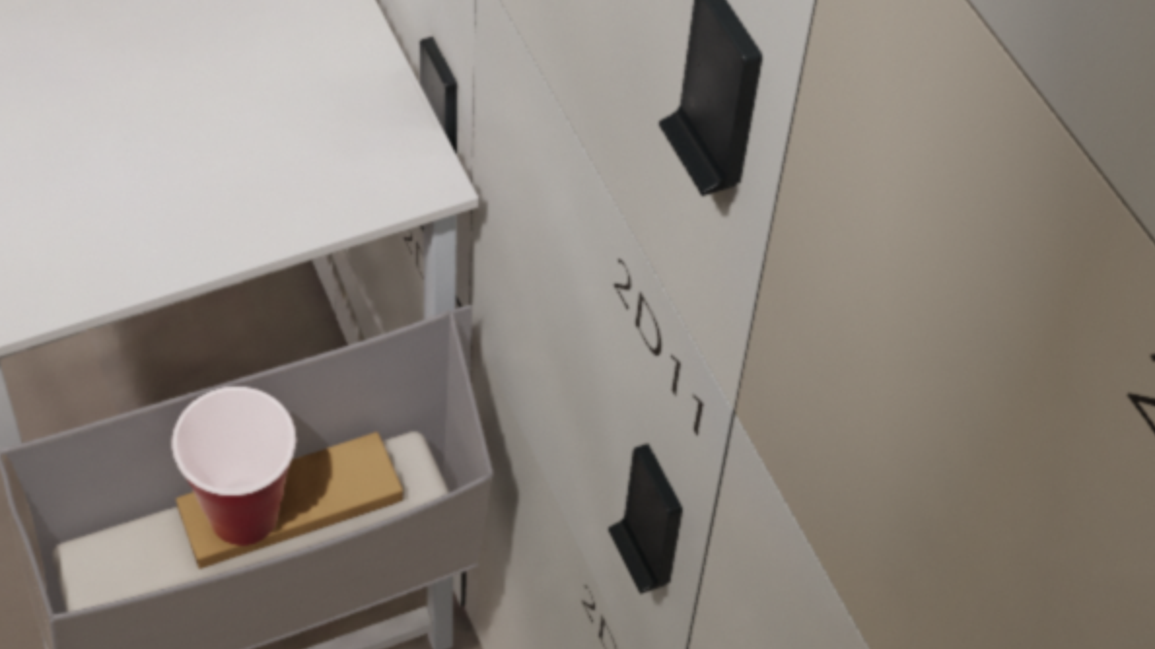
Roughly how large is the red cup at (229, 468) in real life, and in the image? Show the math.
Physical size ≈ 8.8 cm
Edge pixels: (192, 489), (295, 433)
Size in pixels = √((295 − 192)² + (489 − 433)²) = 117 px
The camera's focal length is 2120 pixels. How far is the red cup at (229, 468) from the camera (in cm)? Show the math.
Distance = focal length × physical size / size in pixels = 2120 × 8.8 / 117 = 159.5 cm
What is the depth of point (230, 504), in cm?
160.4
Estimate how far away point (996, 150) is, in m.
0.820
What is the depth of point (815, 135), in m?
0.980
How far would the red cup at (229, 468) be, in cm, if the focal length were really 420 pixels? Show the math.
Distance = focal length × physical size / size in pixels = 420 × 8.8 / 117 = 31.6 cm
